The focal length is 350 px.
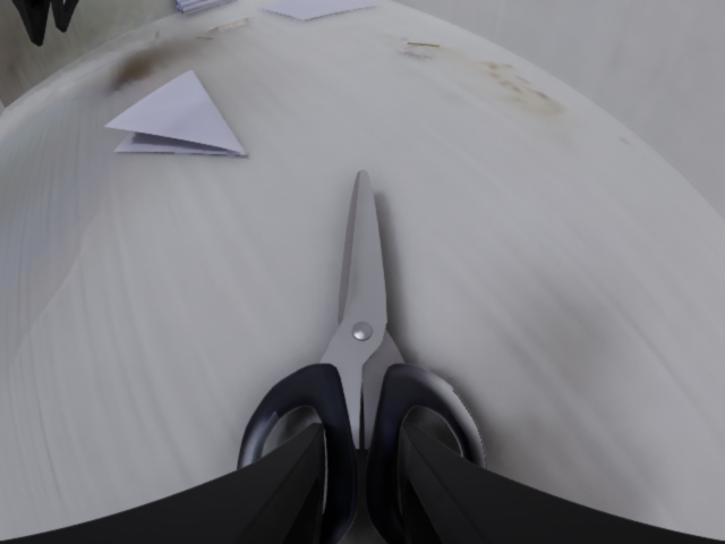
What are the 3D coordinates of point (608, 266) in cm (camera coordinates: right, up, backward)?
(10.9, 0.2, -12.8)

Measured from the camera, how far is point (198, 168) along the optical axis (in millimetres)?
158

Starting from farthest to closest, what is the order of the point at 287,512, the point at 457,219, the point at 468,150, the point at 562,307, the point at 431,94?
the point at 431,94, the point at 468,150, the point at 457,219, the point at 562,307, the point at 287,512

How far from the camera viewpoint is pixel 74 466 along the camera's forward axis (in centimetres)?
8.2

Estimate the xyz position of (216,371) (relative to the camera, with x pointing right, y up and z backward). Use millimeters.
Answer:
(-48, -33, -106)

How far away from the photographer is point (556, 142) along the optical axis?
0.567ft

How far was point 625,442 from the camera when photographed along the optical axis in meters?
0.089

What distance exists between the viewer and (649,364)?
10.4 cm

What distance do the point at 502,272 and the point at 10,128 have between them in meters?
0.484

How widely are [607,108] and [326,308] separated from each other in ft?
0.835

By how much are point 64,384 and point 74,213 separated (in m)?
0.099

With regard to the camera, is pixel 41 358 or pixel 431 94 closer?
pixel 41 358

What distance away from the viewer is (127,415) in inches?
3.74

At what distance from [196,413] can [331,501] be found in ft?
0.179

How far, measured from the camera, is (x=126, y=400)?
0.098 m

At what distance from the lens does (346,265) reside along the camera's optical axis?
0.358 feet

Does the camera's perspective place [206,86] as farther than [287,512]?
Yes

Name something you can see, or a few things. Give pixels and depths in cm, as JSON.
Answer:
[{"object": "black handled scissors", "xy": [338, 396], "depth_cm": 8.4}, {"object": "white folded paper sheet", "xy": [176, 130], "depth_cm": 16.0}]
